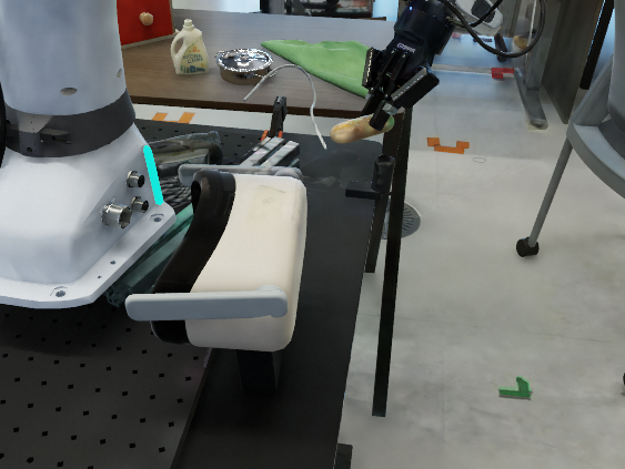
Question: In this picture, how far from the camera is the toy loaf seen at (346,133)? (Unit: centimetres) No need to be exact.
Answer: 87 centimetres

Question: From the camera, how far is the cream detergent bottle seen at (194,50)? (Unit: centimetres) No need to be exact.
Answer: 113 centimetres

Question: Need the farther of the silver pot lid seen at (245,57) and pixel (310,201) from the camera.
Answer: the silver pot lid seen at (245,57)

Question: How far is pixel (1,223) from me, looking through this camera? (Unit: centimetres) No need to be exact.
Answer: 56 centimetres

